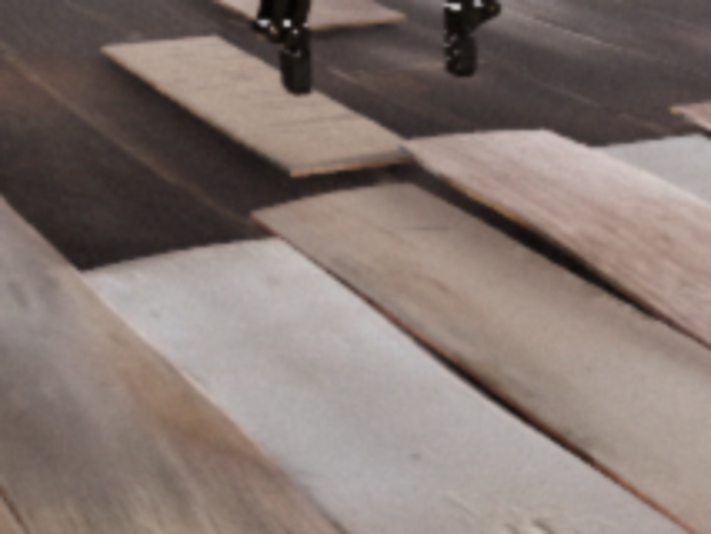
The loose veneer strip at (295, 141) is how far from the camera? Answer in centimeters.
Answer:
97.6 centimetres
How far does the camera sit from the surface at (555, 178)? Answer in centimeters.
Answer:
85.0 centimetres
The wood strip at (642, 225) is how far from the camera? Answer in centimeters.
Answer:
79.3 centimetres
